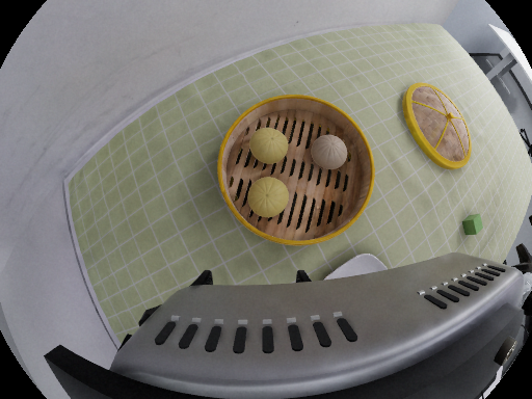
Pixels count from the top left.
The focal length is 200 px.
[INFO] width across the yellow steamed bun near (265, 200): 0.05 metres
